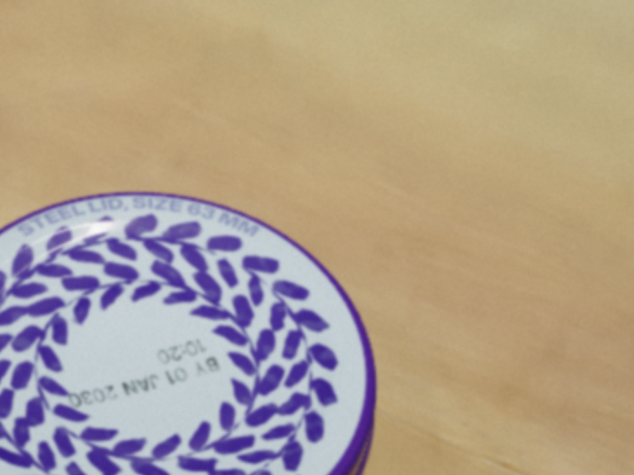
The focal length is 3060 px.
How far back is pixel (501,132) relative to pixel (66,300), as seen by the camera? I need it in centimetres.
Approx. 20.7 cm.
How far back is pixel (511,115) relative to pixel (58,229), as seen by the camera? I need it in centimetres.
Approx. 20.4 cm.
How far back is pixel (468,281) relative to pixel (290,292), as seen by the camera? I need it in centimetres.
Approx. 17.6 cm.
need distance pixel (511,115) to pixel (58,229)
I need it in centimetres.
Approx. 22.1 cm.
